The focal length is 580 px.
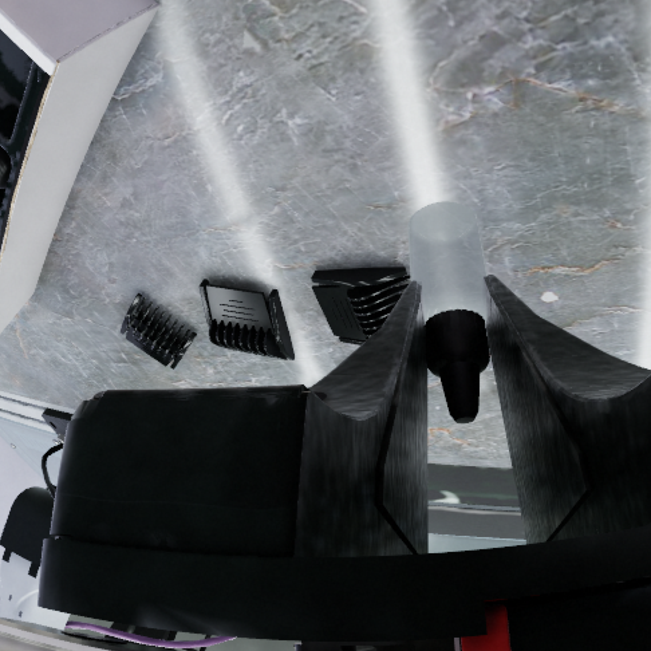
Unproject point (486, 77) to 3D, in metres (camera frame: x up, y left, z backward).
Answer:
(0.087, -0.055, -0.186)

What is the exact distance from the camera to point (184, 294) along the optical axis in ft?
1.098

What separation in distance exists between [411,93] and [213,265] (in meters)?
0.150

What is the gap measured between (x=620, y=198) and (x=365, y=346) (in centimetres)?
15.2

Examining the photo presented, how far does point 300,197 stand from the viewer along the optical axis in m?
0.254

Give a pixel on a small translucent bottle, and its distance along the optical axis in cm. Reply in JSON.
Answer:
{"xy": [453, 240], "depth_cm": 14.3}

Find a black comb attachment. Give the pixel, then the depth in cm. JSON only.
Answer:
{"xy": [248, 311], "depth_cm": 31.1}

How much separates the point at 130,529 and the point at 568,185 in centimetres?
20.9

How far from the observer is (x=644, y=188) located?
0.193 m

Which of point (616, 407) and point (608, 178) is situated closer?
point (616, 407)

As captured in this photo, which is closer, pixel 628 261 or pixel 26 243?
pixel 628 261

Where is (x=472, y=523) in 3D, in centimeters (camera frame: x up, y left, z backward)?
(-15.6, -10.8, -42.7)

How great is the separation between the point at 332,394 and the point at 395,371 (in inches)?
0.51

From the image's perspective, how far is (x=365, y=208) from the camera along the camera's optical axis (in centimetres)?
24.7

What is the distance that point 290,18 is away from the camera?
0.639 ft

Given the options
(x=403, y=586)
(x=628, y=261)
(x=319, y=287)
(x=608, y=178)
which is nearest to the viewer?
(x=403, y=586)

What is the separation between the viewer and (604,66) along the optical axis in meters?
0.166

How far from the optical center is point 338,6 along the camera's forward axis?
185mm

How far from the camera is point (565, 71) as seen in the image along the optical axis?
17.3cm
